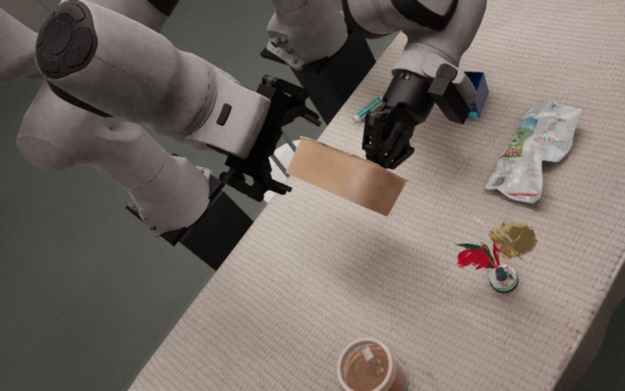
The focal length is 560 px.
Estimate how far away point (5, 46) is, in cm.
85.5
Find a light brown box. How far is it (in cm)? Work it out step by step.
Location: (343, 170)
Opposite edges: (294, 152), (397, 197)
Size in pixels = √((397 - 294)² + (197 - 152)²) = 112 px
Actual size ≈ 15.9 cm
Distance = focal length × actual size / size in pixels = 560 × 15.9 / 112 = 79.5 cm
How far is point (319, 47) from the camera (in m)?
1.273
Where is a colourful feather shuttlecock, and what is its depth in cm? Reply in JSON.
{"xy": [515, 244], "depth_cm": 71.9}
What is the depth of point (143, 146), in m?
1.056
